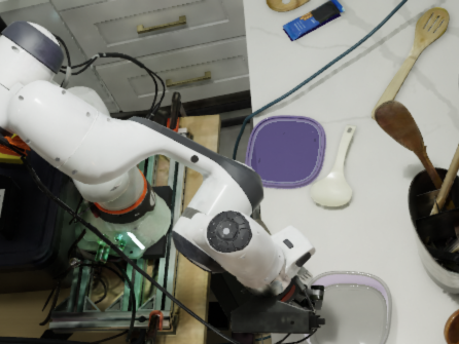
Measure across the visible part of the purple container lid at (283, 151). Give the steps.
Physical size ~ 16.6 cm
Opposite edges: (245, 151), (325, 151)
Size in pixels = 325 - 245 = 80 px
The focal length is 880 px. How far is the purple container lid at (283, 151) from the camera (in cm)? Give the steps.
Distance = focal length * physical size / size in pixels = 880 * 16.6 / 80 = 182.6 cm
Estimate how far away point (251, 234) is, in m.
1.338
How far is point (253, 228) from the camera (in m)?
1.343
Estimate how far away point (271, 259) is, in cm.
138.7
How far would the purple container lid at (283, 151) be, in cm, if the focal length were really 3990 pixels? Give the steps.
Distance = focal length * physical size / size in pixels = 3990 * 16.6 / 80 = 827.9 cm
